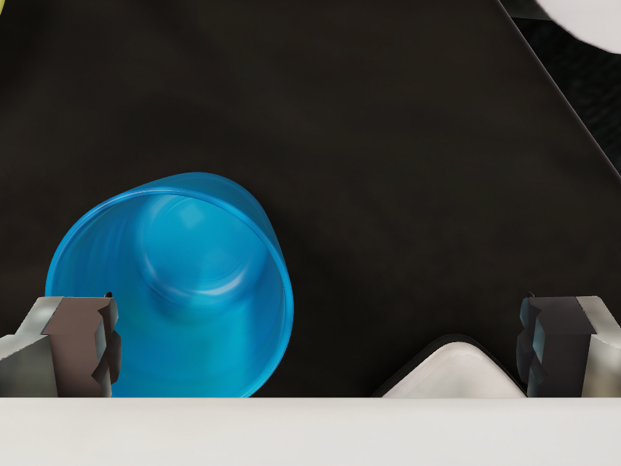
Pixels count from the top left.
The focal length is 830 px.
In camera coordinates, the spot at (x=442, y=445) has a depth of 4.2 inches.
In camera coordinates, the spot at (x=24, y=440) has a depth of 4.2 inches.
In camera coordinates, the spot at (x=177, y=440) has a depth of 4.2 inches.
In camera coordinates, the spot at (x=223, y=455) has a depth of 4.1 inches.
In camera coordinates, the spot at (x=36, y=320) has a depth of 6.1 inches.
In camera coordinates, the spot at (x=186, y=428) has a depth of 4.3 inches.
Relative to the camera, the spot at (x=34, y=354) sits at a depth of 5.8 inches.
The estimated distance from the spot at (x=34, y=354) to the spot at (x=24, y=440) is 1.6 inches.
